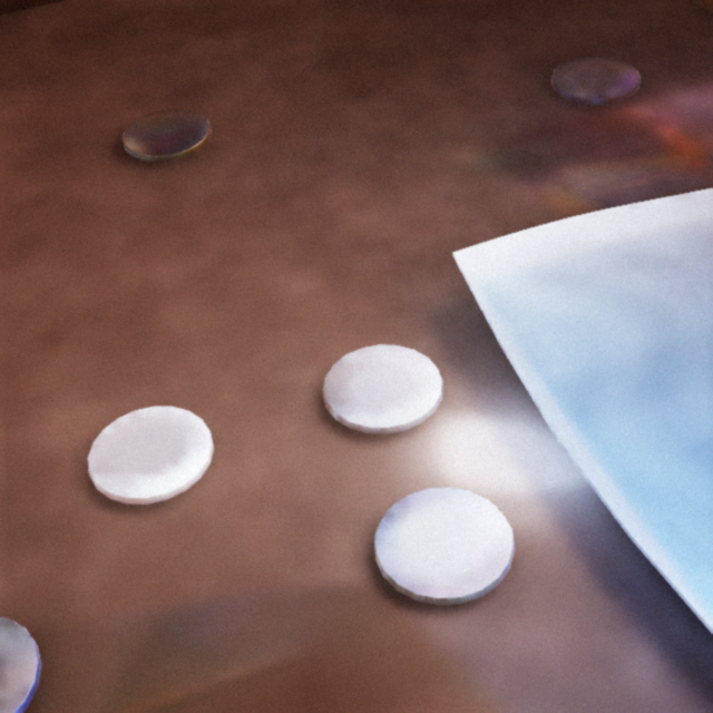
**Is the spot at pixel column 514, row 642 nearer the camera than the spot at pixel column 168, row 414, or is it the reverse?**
spot at pixel column 514, row 642

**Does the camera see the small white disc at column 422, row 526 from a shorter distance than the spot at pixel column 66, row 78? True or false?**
true

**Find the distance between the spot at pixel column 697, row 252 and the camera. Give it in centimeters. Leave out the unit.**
23.1

